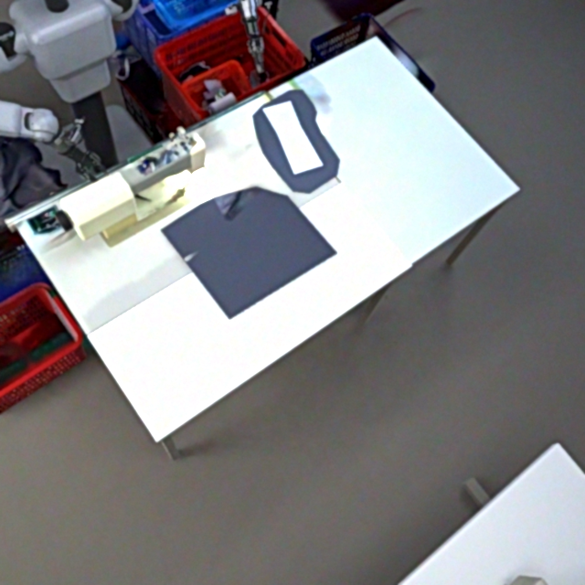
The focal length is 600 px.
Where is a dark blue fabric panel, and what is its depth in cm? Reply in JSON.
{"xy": [279, 157], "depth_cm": 238.9}
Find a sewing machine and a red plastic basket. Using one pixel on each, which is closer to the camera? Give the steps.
Sewing machine: pixel (170, 169), depth ≈ 209.6 cm
Red plastic basket: pixel (22, 355), depth ≈ 269.6 cm
Compare the depths: 209.6 < 269.6
Answer: sewing machine
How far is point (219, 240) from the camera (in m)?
2.215
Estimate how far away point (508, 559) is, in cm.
191.8
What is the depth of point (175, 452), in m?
2.421
